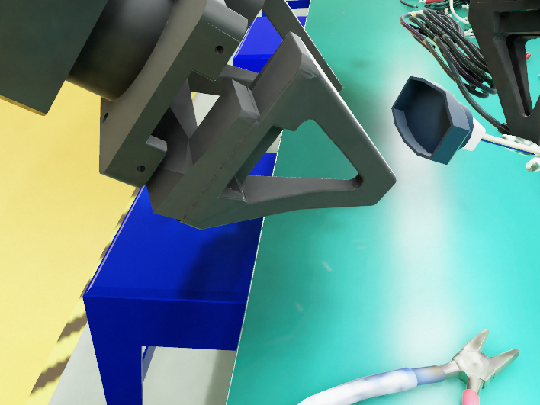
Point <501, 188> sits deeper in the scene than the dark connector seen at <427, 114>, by 20.6 centimeters.
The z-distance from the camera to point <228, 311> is 84.3 centimeters.
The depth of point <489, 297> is 40.5 centimeters.
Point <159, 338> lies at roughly 88.9 centimeters from the camera.
